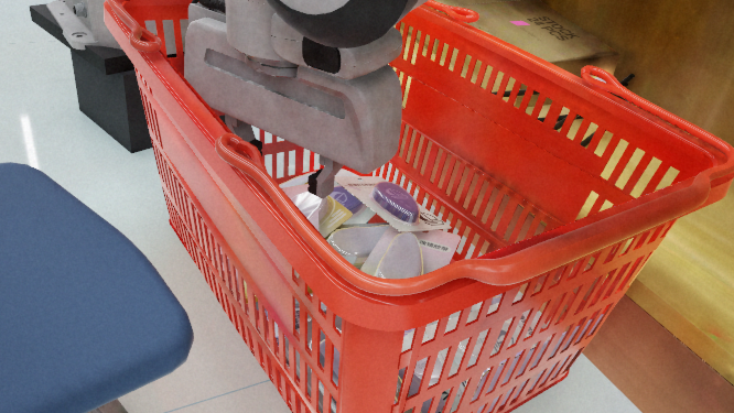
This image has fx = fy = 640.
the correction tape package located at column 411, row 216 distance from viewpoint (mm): 642
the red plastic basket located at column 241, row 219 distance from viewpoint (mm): 438
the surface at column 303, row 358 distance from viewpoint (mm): 414
